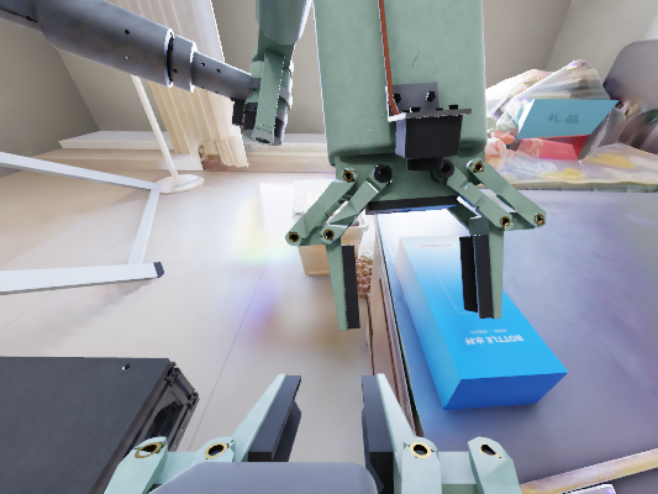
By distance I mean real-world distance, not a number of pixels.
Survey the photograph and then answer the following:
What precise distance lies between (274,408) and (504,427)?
7.35 inches

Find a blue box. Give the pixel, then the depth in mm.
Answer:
[498,357], 170 mm

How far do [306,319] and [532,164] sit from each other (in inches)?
41.47

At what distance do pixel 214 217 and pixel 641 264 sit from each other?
167.0cm

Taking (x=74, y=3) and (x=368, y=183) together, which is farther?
(x=74, y=3)

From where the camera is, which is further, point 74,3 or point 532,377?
point 74,3

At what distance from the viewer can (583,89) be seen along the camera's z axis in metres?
0.916

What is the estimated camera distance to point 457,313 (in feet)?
0.669

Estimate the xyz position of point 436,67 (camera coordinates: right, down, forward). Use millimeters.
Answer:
(59, -97, 129)

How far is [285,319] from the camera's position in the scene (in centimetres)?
90.6

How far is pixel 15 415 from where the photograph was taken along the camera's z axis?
1.175 feet

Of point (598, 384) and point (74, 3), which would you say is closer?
point (598, 384)

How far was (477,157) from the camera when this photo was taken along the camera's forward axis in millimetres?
137

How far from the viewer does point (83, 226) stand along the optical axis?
1498 mm

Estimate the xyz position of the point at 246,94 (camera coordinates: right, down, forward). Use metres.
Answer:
(-0.128, -0.242, 0.404)

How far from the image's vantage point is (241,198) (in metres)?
1.759

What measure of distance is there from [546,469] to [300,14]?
47.8 centimetres

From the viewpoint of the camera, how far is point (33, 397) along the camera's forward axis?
14.82 inches
